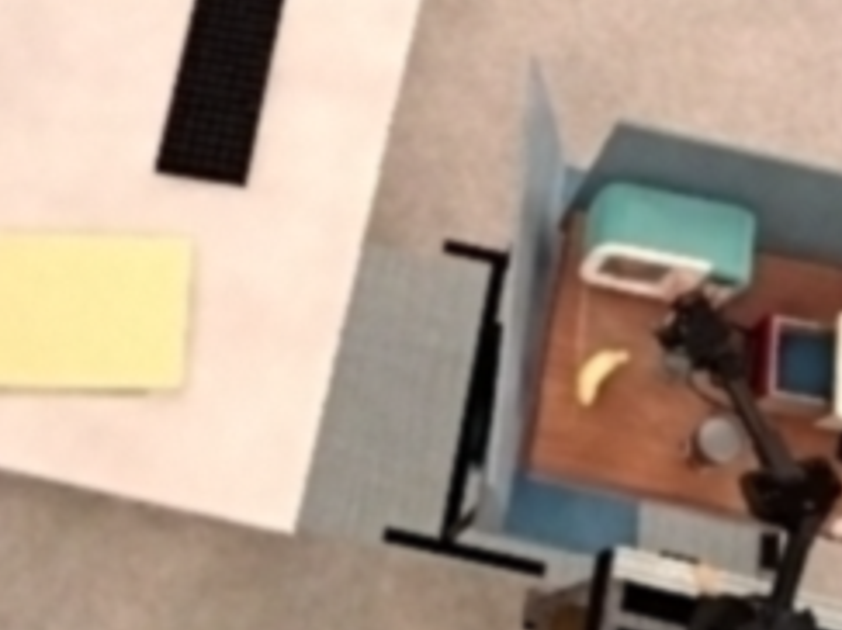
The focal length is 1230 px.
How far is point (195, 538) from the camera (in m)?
2.238
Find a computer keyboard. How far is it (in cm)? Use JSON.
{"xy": [233, 98], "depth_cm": 176.5}
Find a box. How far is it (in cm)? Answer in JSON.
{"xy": [753, 361], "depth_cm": 171.5}
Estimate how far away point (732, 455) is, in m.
1.635
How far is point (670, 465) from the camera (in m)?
1.700
